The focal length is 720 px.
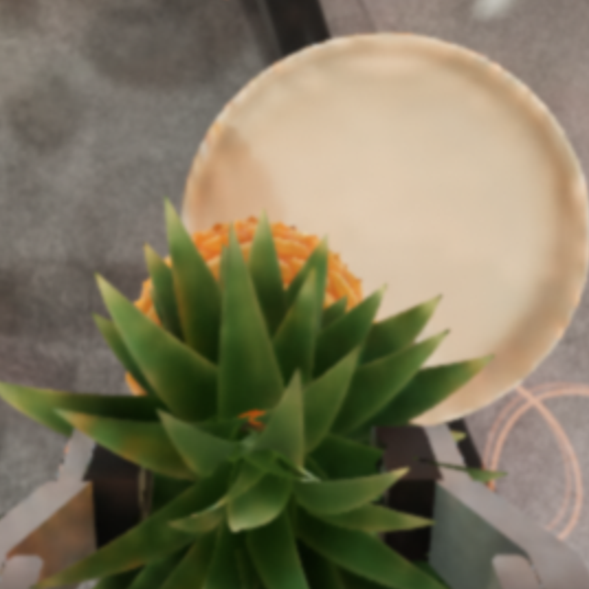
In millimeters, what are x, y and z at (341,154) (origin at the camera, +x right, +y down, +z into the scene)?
(24, -73, 364)

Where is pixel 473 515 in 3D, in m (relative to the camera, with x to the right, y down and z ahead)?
(0.029, 0.034, 0.131)

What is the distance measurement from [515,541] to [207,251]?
146 millimetres

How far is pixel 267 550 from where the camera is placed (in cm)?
13.5

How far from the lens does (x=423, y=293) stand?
376mm

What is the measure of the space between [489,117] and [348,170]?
7.6cm

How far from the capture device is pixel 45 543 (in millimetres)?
125

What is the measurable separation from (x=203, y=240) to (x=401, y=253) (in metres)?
0.144

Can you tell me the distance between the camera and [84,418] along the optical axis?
12.7 centimetres

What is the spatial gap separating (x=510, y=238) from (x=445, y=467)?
25.5 cm

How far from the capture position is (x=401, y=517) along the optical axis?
11.3 cm

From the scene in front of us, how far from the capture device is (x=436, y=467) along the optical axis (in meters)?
0.140

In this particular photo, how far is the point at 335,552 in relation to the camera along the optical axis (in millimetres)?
136

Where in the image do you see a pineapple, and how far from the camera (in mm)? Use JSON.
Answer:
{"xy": [269, 510], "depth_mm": 119}

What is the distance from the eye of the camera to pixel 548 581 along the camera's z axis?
119 mm
